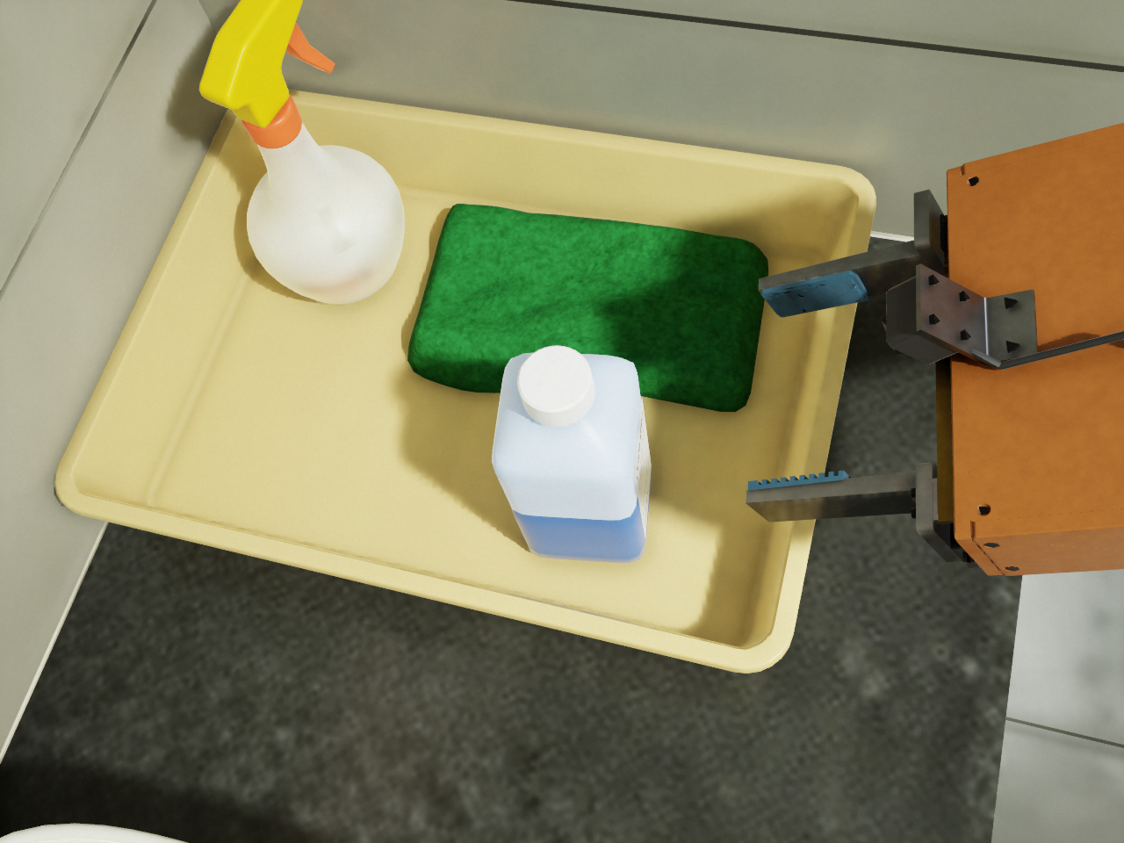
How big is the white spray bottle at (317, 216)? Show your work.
Actual span ≈ 9.4 cm
Edge pixels: (256, 186), (399, 257)
Span in the image = sqrt((399 - 256)^2 + (257 - 186)^2) = 160 px
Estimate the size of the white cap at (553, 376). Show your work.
Actual span ≈ 3.6 cm
Edge pixels: (546, 347), (565, 425)
Span in the image = sqrt((565 - 546)^2 + (425 - 347)^2) = 80 px
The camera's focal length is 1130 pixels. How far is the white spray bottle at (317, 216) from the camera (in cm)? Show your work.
Depth = focal length * actual span / span in the image = 1130 * 9.4 / 160 = 66.4 cm
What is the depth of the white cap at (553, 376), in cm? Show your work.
Depth = focal length * actual span / span in the image = 1130 * 3.6 / 80 = 50.9 cm
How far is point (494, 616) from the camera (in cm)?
63.0
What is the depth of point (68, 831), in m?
0.48
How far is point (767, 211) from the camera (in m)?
0.68
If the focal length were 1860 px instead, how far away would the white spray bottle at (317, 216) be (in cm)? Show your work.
Depth = focal length * actual span / span in the image = 1860 * 9.4 / 160 = 109.3 cm
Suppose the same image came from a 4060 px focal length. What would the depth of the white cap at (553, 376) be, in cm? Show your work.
Depth = focal length * actual span / span in the image = 4060 * 3.6 / 80 = 182.7 cm
